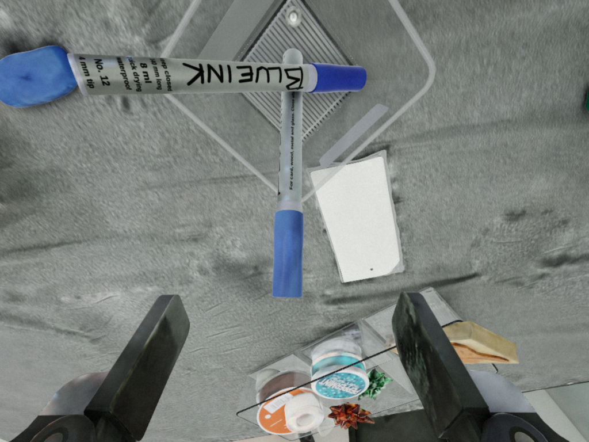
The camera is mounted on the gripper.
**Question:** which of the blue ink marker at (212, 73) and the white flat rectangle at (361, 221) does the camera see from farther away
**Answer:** white flat rectangle

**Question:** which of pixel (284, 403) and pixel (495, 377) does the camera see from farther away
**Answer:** pixel (284, 403)

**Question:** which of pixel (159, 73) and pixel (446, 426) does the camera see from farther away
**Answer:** pixel (159, 73)

